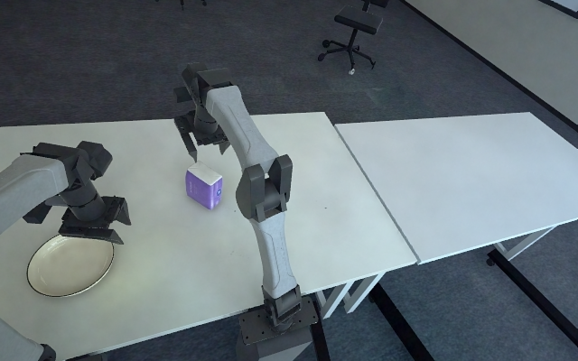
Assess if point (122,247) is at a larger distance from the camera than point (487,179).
No.
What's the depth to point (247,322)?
Approximately 73cm.
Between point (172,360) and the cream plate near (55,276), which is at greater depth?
Point (172,360).
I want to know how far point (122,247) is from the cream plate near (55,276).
Approximately 15cm.
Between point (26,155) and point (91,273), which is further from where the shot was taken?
Point (91,273).
